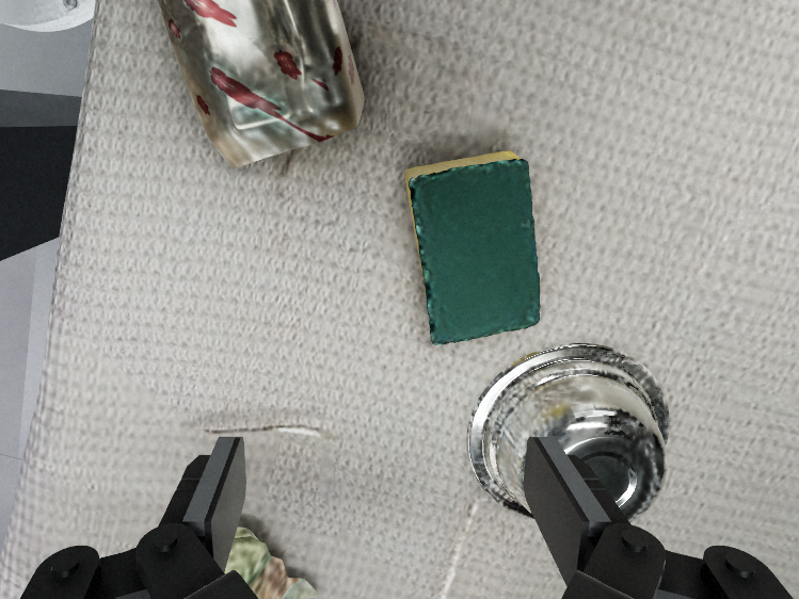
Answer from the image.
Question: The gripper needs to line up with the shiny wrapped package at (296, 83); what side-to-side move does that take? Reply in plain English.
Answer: For the fingers to line up with the shiny wrapped package at (296, 83), the hand should shift 1.4 inches left.

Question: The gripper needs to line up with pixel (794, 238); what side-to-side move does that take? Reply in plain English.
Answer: For the fingers to line up with pixel (794, 238), the hand should shift 10.0 inches right.

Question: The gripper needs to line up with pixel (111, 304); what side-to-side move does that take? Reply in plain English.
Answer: For the fingers to line up with pixel (111, 304), the hand should shift 6.0 inches left.

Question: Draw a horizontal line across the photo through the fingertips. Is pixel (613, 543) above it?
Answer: No.

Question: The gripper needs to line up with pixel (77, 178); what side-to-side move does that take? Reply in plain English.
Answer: For the fingers to line up with pixel (77, 178), the hand should shift 6.5 inches left.

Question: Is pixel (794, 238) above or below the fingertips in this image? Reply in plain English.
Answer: Pixel (794, 238) appears above the fingertips in the image.

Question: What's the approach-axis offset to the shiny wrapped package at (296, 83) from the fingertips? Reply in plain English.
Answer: The gripper's remaining advance to be level with the shiny wrapped package at (296, 83) is 4.6 inches.

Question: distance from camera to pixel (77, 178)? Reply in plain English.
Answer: The camera is separated from pixel (77, 178) by 11.5 inches.

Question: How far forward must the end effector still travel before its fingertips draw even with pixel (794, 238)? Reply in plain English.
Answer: The remaining forward travel before the fingers are even with pixel (794, 238) is 6.2 inches.

